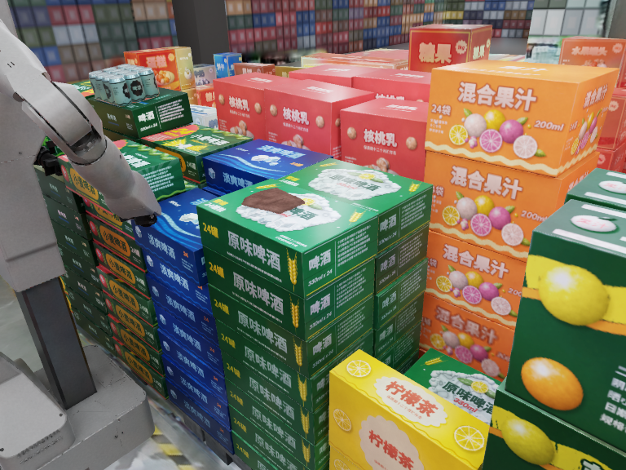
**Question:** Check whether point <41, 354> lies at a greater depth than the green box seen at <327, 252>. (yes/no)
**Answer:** Yes.

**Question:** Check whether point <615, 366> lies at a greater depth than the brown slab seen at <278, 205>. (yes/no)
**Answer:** No.

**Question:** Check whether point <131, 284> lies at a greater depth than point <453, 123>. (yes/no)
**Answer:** Yes.

